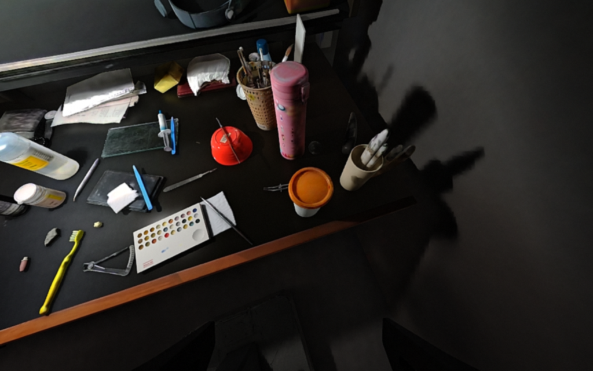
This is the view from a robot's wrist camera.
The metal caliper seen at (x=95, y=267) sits 37 cm from the camera.
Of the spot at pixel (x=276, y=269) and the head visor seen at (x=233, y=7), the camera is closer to the head visor seen at (x=233, y=7).
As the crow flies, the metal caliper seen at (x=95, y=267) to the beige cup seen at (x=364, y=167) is 61 cm.
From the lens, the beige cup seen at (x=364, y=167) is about 37 cm away.
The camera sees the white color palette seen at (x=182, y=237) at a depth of 38 cm.
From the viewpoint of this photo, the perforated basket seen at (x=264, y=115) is 46 cm away.
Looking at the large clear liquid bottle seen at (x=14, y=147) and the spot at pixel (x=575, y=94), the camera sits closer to the spot at pixel (x=575, y=94).
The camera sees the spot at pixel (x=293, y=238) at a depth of 39 cm.
